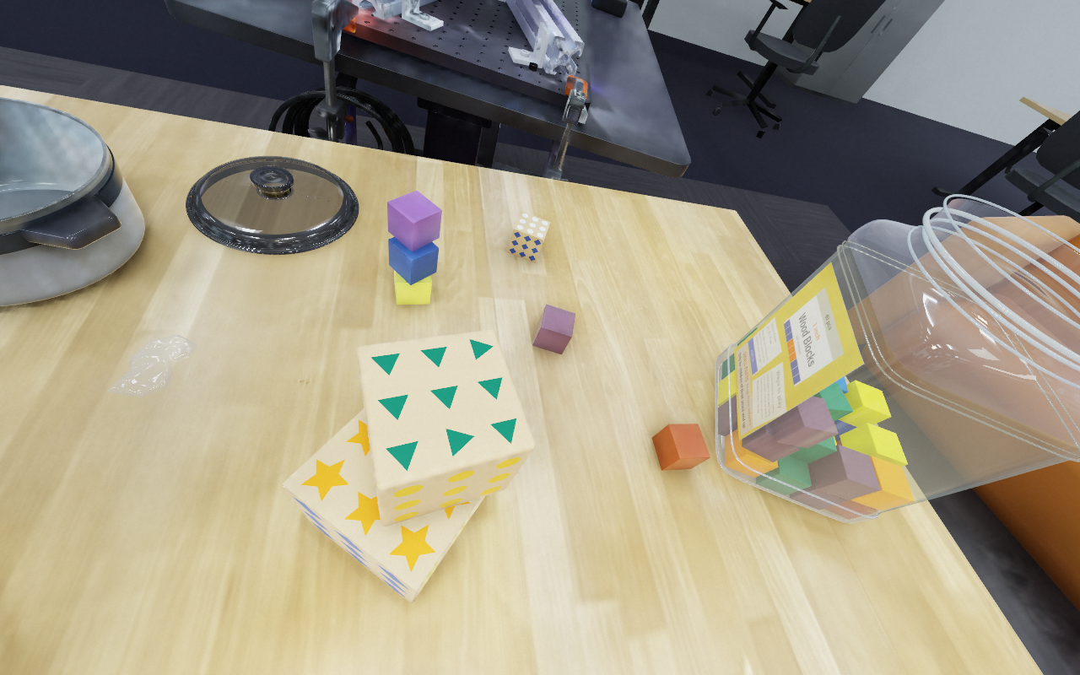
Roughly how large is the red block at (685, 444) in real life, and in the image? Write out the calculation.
Real size ≈ 3.5 cm
Edge pixels: (656, 453), (703, 439)
Apparent size = √((703 - 656)² + (453 - 439)²) = 49 px
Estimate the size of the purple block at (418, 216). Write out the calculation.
Real size ≈ 4.0 cm
Edge pixels: (389, 232), (438, 207)
Apparent size = √((438 - 389)² + (232 - 207)²) = 55 px
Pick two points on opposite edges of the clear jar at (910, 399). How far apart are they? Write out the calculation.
Real size ≈ 17.3 cm
Edge pixels: (863, 226), (938, 497)
Apparent size = √((938 - 863)² + (497 - 226)²) = 281 px
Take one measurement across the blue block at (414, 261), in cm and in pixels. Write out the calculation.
Real size ≈ 3.4 cm
Edge pixels: (389, 259), (436, 264)
Apparent size = √((436 - 389)² + (264 - 259)²) = 47 px
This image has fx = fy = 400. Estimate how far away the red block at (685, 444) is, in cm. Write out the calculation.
Distance from the camera = focal length × real size / apparent size = 400 × 3.5 / 49 = 28.6 cm
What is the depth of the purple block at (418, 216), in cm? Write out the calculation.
Distance from the camera = focal length × real size / apparent size = 400 × 4.0 / 55 = 29.1 cm
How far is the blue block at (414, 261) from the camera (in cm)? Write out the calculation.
Distance from the camera = focal length × real size / apparent size = 400 × 3.4 / 47 = 28.9 cm
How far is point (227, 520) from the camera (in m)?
0.205
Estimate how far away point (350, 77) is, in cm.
48.1
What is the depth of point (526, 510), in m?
0.249
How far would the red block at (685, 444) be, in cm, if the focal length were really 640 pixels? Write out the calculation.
Distance from the camera = focal length × real size / apparent size = 640 × 3.5 / 49 = 45.7 cm
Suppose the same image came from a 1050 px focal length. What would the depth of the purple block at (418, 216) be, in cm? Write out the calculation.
Distance from the camera = focal length × real size / apparent size = 1050 × 4.0 / 55 = 76.4 cm
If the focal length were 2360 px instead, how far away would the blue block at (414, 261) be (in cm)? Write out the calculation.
Distance from the camera = focal length × real size / apparent size = 2360 × 3.4 / 47 = 170.7 cm
